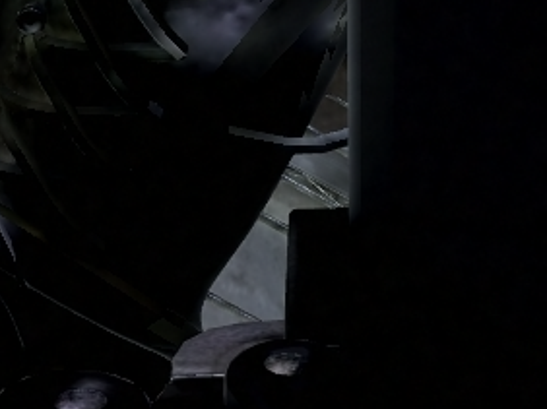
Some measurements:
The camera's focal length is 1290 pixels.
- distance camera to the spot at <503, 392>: 16 centimetres
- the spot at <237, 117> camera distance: 28 centimetres
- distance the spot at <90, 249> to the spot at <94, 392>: 14 centimetres
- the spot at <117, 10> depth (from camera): 26 centimetres
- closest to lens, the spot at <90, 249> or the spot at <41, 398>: the spot at <41, 398>
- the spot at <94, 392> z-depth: 12 centimetres
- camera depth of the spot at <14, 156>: 26 centimetres
